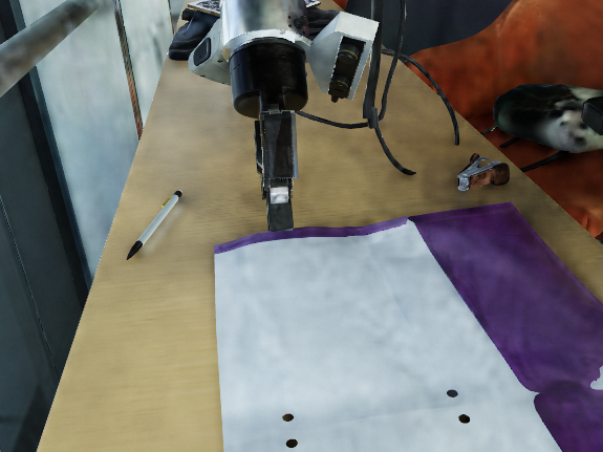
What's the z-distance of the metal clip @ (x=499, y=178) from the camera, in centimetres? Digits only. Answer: 66.9
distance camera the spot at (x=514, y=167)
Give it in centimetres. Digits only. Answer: 71.4
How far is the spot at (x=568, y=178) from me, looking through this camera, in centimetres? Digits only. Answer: 134.4
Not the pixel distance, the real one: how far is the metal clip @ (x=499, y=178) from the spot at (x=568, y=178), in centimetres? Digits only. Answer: 76.6
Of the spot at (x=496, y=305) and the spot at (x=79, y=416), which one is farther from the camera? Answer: spot at (x=496, y=305)
